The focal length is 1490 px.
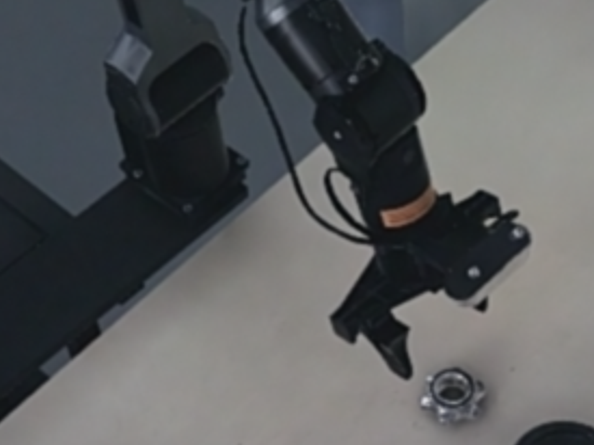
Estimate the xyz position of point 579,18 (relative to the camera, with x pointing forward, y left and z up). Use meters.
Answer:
(1.517, -0.288, 0.208)

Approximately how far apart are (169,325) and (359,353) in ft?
0.565

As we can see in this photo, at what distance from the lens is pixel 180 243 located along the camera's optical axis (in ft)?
4.377

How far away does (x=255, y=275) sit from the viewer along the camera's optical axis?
4.416 feet

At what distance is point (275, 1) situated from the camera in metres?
1.001

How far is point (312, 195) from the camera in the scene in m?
1.400

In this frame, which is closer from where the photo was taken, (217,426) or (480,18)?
(217,426)

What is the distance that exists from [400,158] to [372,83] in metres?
0.059

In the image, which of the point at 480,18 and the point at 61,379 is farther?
the point at 480,18

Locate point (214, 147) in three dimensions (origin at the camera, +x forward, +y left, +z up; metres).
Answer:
(1.309, 0.072, 0.065)

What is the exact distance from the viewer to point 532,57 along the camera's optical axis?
1489mm

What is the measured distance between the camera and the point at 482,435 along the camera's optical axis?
1220 mm

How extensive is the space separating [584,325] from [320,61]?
411mm

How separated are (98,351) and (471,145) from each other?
0.405 m

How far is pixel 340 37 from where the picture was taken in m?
0.976

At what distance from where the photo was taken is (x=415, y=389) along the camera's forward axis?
4.114 ft
